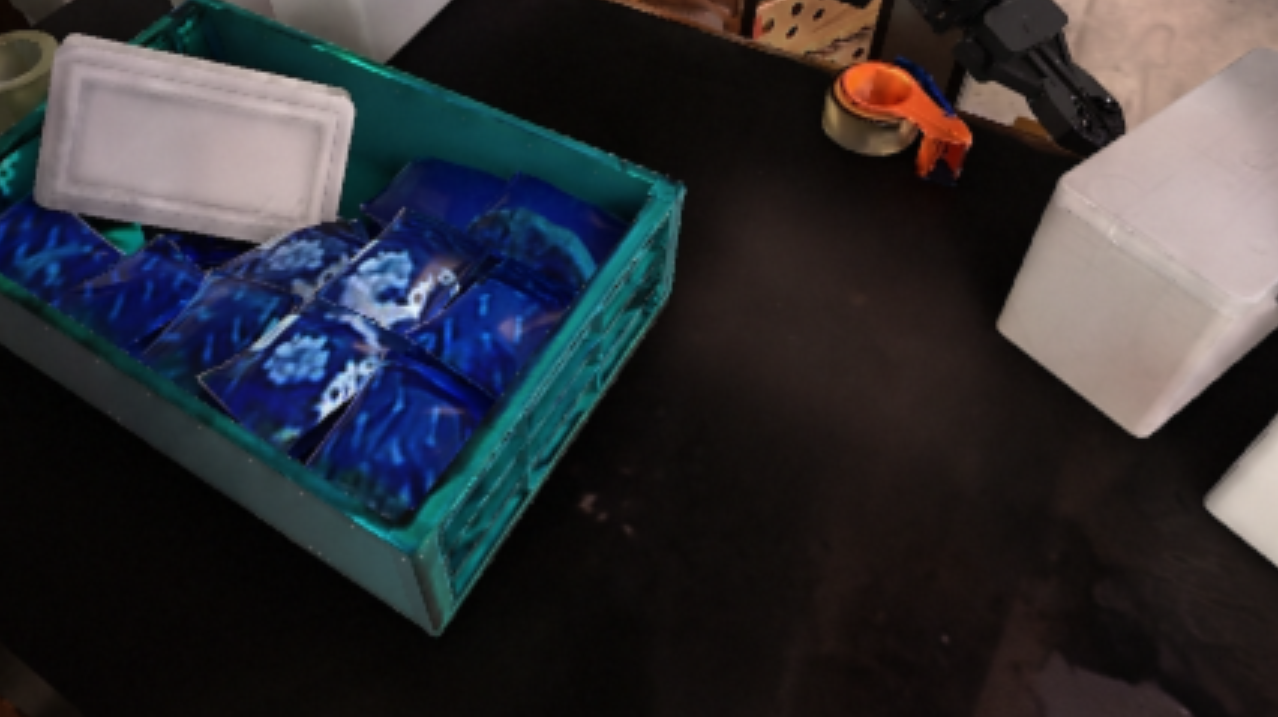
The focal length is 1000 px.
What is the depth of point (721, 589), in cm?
80.5
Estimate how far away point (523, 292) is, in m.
0.86
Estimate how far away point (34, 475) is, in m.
0.92
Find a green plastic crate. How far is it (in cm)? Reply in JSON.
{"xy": [280, 487], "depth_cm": 74.3}
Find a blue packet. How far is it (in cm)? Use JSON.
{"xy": [559, 238], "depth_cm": 90.9}
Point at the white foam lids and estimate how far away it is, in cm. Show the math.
Position in the image: (253, 163)
Edge pixels: (45, 123), (344, 173)
Size in the image = √((344 - 45)² + (173 - 123)²) = 303 px
Actual size ≈ 28.3 cm
Distance from the camera = focal length × actual size / size in the image = 1000 × 28.3 / 303 = 93.4 cm
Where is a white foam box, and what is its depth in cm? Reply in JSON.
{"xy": [1072, 328], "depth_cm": 85.1}
